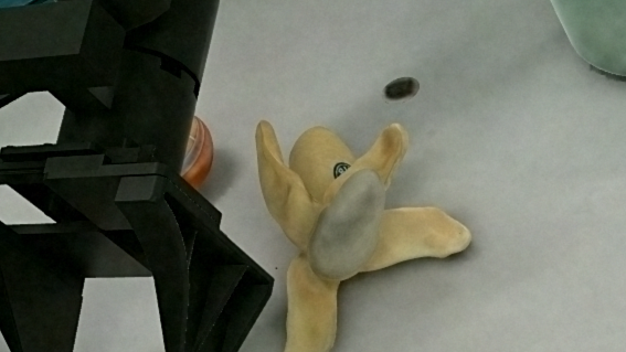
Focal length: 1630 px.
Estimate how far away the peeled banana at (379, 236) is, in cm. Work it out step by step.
Physical size ≈ 8.0 cm
Edges: (298, 247), (464, 226)
Size in pixels = sqrt((464 - 298)^2 + (247 - 226)^2) = 167 px
Distance = focal length * physical size / size in pixels = 1630 * 8.0 / 167 = 78.1 cm
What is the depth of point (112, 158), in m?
0.672
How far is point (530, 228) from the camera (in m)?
0.780
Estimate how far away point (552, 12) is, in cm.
90.5
